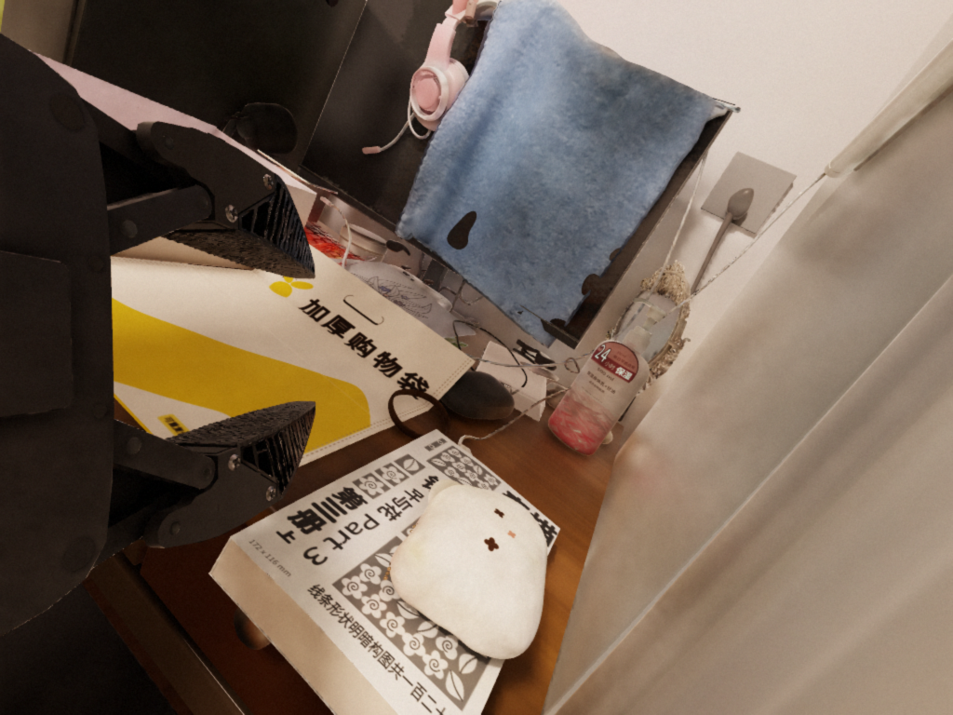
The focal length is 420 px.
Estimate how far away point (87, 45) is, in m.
0.479
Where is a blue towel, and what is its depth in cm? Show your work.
Location: (561, 143)
Edges: (456, 93), (637, 228)
Size in the image = √((637 − 456)² + (228 − 93)²) = 226 px
Real size ≈ 30.4 cm
Depth = focal length × real size ÷ size in the image = 420 × 30.4 ÷ 226 = 56.5 cm
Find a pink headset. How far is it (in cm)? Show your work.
Location: (436, 68)
Edges: (417, 69), (456, 92)
Size in the image = √((456 − 417)² + (92 − 69)²) = 45 px
Real size ≈ 6.2 cm
Depth = focal length × real size ÷ size in the image = 420 × 6.2 ÷ 45 = 57.9 cm
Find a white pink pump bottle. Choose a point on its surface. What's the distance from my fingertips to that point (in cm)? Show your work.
Where the fingertips would meet: at (309, 340), depth ≈ 19.8 cm
White pink pump bottle: at (580, 424), depth ≈ 48.6 cm
Ahead = object depth − fingertip depth = 48.6 − 19.8 = 28.8 cm
Right of the fingertips ≈ 19.9 cm
Down from the fingertips ≈ 8.6 cm
Distance = √(ahead² + right² + down²) = √(28.8² + 19.9² + 8.6²) = 36.0 cm
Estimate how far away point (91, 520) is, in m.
0.067
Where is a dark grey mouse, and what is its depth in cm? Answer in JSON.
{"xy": [471, 400], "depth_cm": 42.2}
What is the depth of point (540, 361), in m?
0.612
